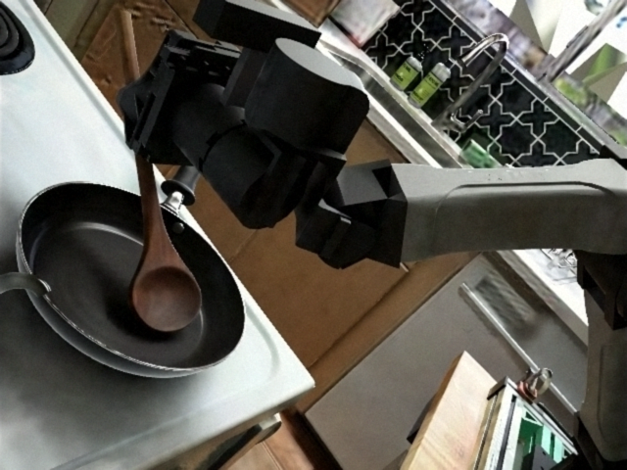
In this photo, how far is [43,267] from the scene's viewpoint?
46.4 cm

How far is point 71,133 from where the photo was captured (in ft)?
2.131

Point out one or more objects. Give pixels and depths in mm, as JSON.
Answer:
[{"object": "faucet", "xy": [447, 115], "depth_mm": 2158}, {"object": "wooden spoon", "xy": [160, 276], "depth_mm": 500}, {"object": "taller green soap bottle", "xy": [416, 95], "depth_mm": 2208}]

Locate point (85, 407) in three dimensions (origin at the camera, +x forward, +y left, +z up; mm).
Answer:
(415, 159, -121)

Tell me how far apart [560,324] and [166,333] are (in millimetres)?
1258

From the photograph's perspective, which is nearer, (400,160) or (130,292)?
(130,292)

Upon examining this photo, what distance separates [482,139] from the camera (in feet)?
7.216

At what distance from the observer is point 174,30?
0.431m

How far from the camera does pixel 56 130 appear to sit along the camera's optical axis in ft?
2.084

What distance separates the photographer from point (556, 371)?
1.503 m

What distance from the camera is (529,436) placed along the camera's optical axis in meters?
0.907

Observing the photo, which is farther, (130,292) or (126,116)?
(126,116)

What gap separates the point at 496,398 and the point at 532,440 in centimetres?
7.7

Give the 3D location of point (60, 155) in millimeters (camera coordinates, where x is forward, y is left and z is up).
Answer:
(608, 259, 82)

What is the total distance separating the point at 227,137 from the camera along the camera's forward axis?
0.406 meters

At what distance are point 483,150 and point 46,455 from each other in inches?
77.38

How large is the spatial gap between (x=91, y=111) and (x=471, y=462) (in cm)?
63.9

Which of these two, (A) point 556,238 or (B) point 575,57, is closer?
(A) point 556,238
